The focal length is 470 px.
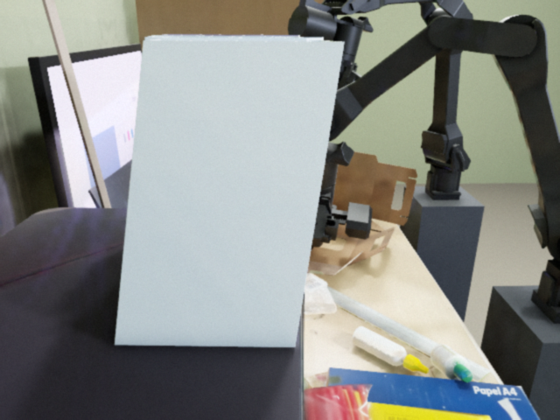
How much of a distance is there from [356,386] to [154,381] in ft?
0.731

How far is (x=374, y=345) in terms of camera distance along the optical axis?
0.559 metres

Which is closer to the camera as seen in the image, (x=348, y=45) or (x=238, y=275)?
(x=238, y=275)

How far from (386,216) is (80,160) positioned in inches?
22.05

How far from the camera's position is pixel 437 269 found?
1.106 meters

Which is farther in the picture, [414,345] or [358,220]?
[358,220]

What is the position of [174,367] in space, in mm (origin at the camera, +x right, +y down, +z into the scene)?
(-71, 106, 318)

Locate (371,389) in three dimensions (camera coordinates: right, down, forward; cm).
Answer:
(9.4, 18.5, 48.6)

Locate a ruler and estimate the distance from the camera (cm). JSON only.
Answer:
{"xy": [402, 334], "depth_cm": 60.6}

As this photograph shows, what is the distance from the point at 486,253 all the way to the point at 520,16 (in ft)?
7.052

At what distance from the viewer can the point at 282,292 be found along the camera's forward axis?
1.084 feet

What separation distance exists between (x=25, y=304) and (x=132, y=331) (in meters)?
0.116

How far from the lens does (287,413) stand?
28.1 cm

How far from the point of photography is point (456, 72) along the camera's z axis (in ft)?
3.211

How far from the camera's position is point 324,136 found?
1.025 ft

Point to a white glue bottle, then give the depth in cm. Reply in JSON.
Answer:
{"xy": [374, 343], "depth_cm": 56.1}

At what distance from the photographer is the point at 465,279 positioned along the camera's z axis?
3.672 ft

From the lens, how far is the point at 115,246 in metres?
0.489
